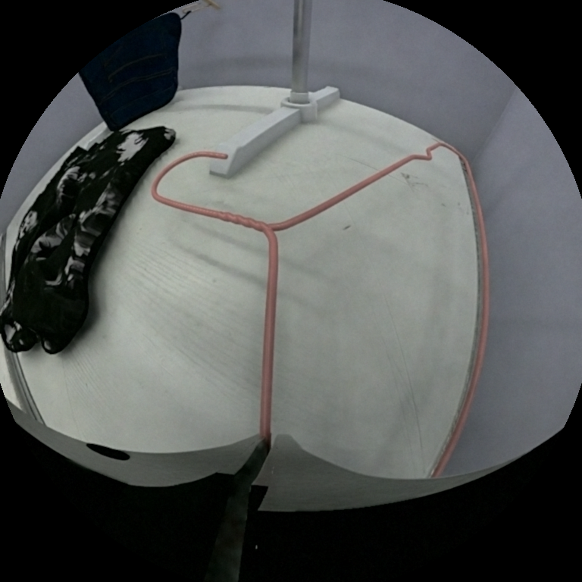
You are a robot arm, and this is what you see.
(1) Less than 0.2 meters from the camera: is that where the dark blue jeans near (151, 101) is? Format: JSON
Solution: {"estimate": false}
(2) If I'm looking through this camera, how far away is the pink hanger near (266, 380)? In m, please. Format: JSON
Solution: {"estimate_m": 0.069}
(3) From where the camera stands, is the clothes rack near (267, 132) or point (350, 81) closer? Format: JSON
Solution: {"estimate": "clothes rack near (267, 132)"}
(4) camera to point (171, 258) distance pls
In m, please. Format: JSON
Solution: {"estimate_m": 0.146}
